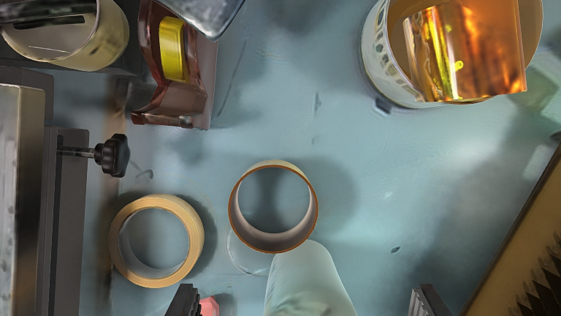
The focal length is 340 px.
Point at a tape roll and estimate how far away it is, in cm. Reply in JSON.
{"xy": [295, 235], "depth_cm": 36.2}
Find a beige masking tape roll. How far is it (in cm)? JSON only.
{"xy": [190, 221], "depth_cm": 37.0}
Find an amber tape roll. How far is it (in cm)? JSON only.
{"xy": [464, 57], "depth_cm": 25.9}
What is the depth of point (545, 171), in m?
0.368
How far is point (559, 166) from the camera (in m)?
0.359
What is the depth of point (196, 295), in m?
0.130
